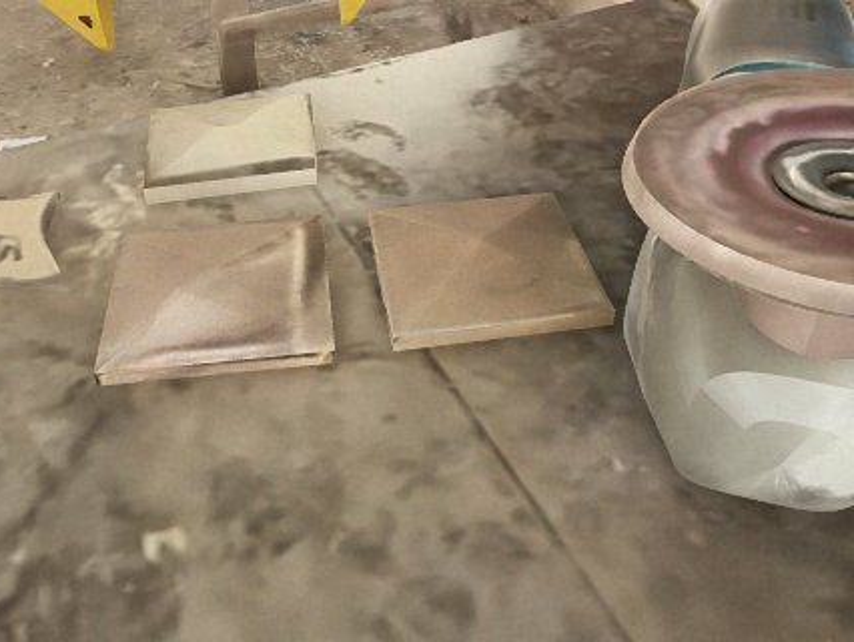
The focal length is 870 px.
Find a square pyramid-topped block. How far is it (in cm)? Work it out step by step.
Location: (494, 265)
Endpoints: (379, 281), (585, 256)
Size in pixels = √((585 − 379)² + (281 − 256)²) = 208 px
Physical size ≈ 7.0 cm
Depth = focal length × physical size ÷ size in pixels = 870 × 7.0 ÷ 208 = 29.3 cm
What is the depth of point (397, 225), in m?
0.309
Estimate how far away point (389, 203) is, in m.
0.335
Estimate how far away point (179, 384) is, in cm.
26.9
